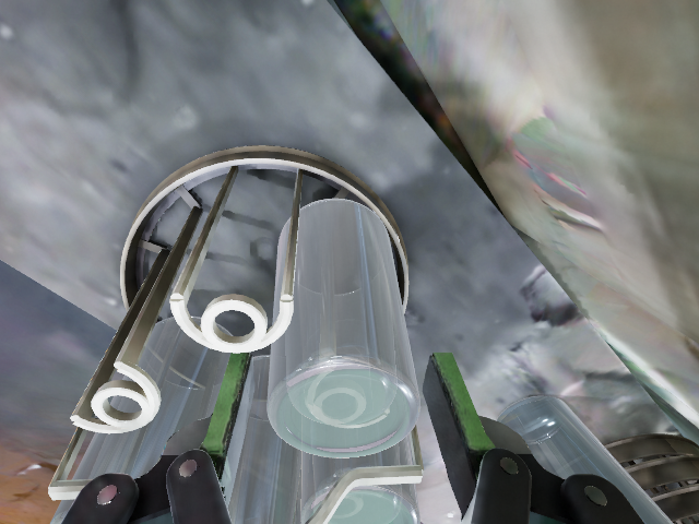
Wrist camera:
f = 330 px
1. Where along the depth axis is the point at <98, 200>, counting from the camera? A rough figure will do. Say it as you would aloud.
Twenty-one centimetres.
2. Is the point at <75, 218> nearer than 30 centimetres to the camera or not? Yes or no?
Yes.
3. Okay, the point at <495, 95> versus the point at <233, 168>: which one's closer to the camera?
The point at <233, 168>.
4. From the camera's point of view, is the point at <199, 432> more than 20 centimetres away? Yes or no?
No.
